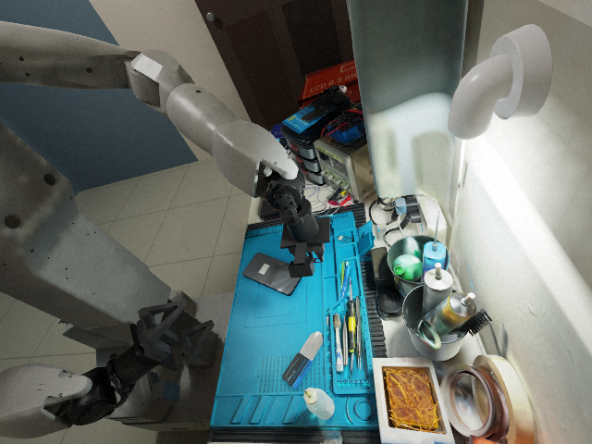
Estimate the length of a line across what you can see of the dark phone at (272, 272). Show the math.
Actual size ~ 7.5 cm
Edge pixels: (267, 286), (279, 259)
Size in the image = sqrt((279 - 267)**2 + (286 - 259)**2) = 30 px
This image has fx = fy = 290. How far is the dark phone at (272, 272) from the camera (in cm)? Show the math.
Depth = focal length * actual size / size in the image = 290 * 7.5 / 30 = 72.5 cm
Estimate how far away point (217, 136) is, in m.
0.524
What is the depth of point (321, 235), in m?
0.578
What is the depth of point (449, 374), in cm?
44.9
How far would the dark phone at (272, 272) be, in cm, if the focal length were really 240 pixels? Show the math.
Depth = focal length * actual size / size in the image = 240 * 7.5 / 30 = 60.0 cm
